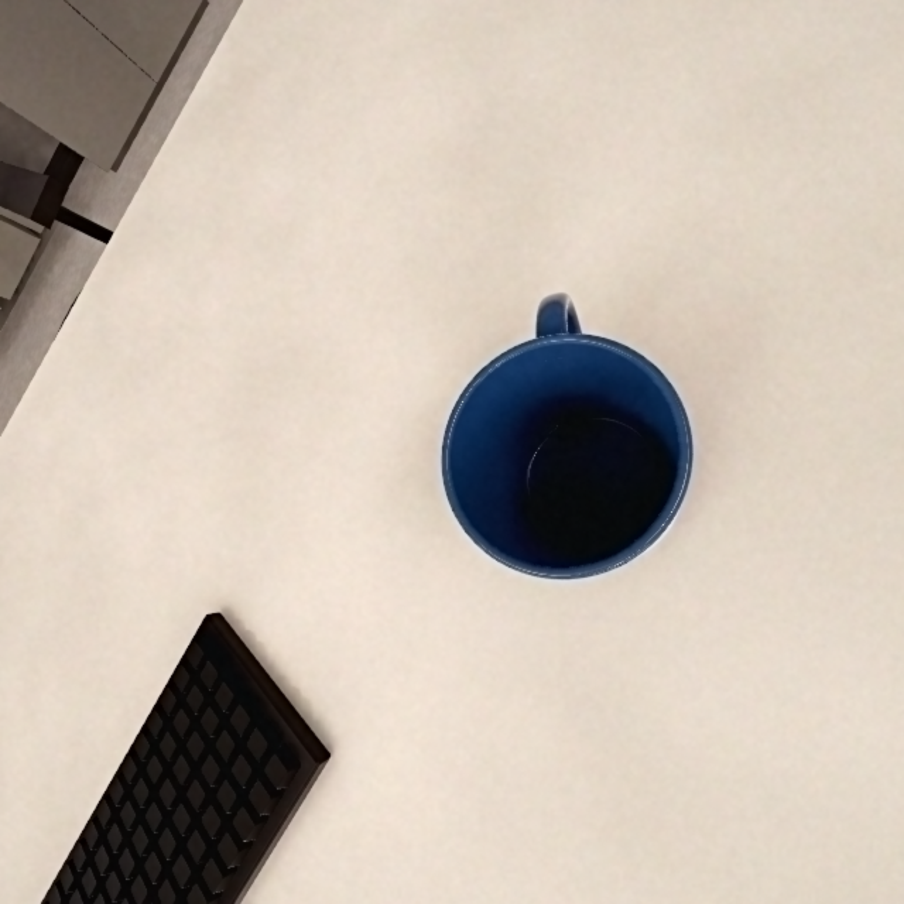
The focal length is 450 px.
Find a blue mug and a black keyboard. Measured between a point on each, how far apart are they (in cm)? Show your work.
Blue mug: at (567, 465), depth: about 22.8 cm
Black keyboard: at (201, 807), depth: about 27.4 cm
Offset in the image plane: about 30.0 cm
Depth offset = 27.4 - 22.8 = 4.6 cm
Distance = sqrt(offset in the image plane^2 + depth offset^2) = sqrt(30.0^2 + 4.6^2) = 30.4 cm
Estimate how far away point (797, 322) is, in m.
0.202
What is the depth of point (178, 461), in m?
0.373
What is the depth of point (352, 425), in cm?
30.1
